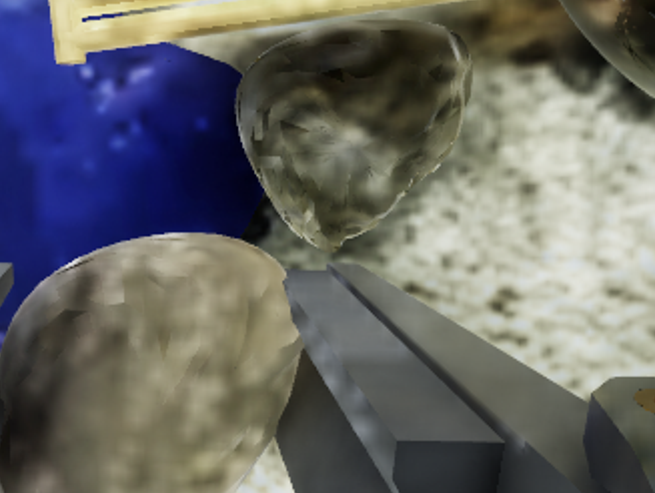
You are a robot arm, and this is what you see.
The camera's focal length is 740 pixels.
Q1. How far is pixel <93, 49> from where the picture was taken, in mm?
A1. About 76 millimeters

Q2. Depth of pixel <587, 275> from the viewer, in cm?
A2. About 12.5 centimeters

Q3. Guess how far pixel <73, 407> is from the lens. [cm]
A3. About 8.8 centimeters

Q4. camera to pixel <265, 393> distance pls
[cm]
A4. About 9.6 centimeters

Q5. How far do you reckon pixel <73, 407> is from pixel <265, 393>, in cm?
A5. About 2.5 centimeters

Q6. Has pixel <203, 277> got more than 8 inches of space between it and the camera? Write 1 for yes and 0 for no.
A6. 0

